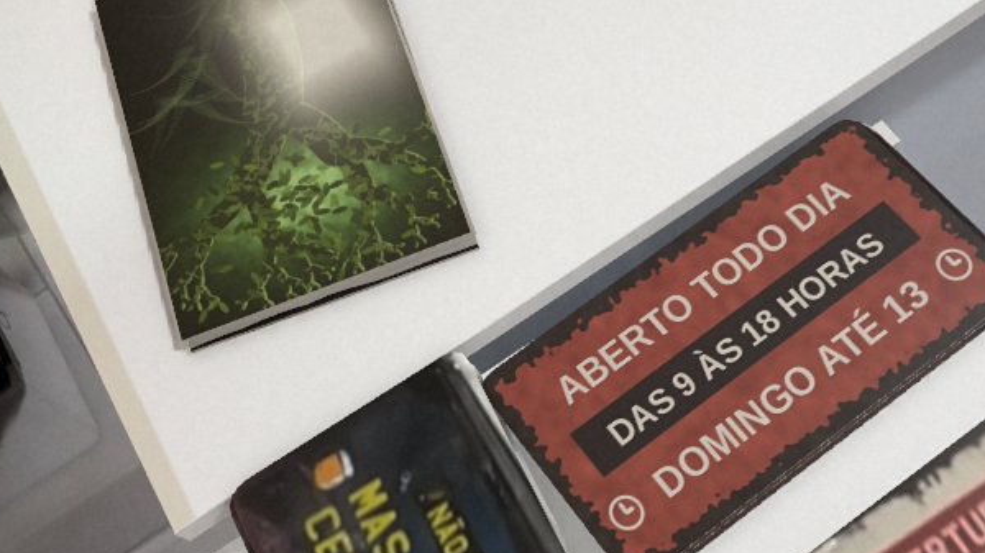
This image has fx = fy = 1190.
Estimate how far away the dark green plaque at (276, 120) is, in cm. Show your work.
Actual size ≈ 20.8 cm
Edges: (136, 172), (416, 69)
Size in the image = √((416 − 136)² + (172 − 69)²) = 298 px
Depth = focal length × actual size / size in the image = 1190 × 20.8 / 298 = 83.1 cm
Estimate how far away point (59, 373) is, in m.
1.880
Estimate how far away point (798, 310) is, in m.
0.735
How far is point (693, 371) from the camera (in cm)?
73.3
